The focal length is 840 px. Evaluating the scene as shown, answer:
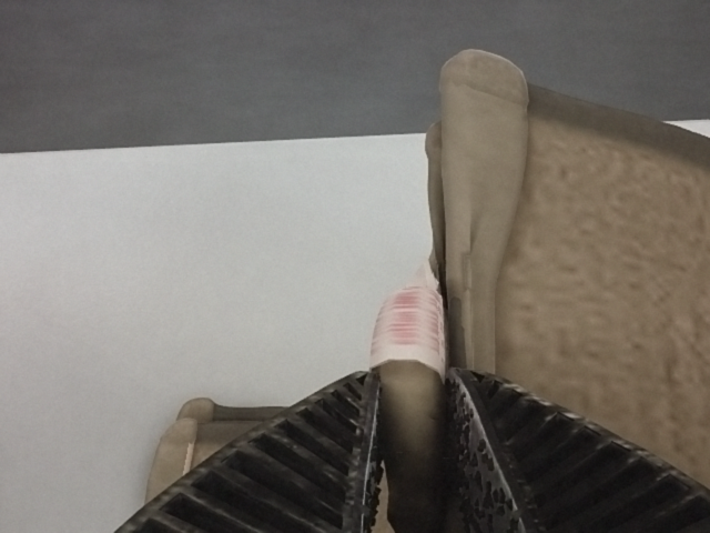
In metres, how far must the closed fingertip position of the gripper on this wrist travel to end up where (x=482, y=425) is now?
0.020

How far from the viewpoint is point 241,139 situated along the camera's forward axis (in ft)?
4.749

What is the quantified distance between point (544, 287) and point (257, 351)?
27.5 cm

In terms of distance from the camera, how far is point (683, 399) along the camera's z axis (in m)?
0.142

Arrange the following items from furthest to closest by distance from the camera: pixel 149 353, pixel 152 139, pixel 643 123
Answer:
1. pixel 152 139
2. pixel 149 353
3. pixel 643 123

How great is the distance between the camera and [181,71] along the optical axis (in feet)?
4.989

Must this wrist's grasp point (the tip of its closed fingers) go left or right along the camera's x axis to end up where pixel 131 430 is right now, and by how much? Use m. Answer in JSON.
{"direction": "left", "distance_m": 0.110}

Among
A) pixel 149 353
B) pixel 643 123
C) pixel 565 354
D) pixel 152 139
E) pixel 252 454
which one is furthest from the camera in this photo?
pixel 152 139

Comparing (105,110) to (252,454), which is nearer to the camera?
(252,454)

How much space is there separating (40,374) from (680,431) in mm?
328

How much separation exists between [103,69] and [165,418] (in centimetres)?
127.0

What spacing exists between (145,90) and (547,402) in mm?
1490

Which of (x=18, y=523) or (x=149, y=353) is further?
(x=149, y=353)

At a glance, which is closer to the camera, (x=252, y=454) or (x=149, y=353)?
(x=252, y=454)

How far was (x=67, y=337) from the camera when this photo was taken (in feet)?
1.331

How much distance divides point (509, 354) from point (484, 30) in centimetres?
151.1

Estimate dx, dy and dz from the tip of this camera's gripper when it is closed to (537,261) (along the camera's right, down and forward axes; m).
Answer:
(0.023, -0.020, 0.024)

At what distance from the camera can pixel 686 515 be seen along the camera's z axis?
0.288 ft

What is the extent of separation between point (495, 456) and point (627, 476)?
0.58 inches

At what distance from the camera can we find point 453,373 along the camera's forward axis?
0.367 ft

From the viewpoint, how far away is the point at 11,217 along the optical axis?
0.437 metres

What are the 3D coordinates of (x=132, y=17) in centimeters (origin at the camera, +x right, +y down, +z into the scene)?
(-41.8, -46.8, 158.5)

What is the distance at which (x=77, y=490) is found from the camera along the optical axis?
0.372 metres

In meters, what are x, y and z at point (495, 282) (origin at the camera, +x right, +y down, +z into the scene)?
(0.023, 0.003, 0.138)

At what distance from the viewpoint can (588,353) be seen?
0.138m

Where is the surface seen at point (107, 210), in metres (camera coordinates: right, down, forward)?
(-0.129, -0.029, 0.438)

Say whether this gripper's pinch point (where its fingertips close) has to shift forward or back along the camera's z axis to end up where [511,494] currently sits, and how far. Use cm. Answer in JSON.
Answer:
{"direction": "back", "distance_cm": 3.0}
